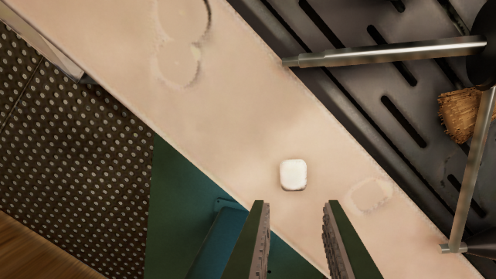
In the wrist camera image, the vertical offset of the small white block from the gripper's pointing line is 0.7 in up.
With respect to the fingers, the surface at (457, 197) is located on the right.
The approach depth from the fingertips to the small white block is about 1.3 in.
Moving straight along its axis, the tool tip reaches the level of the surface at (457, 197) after 1.8 in.
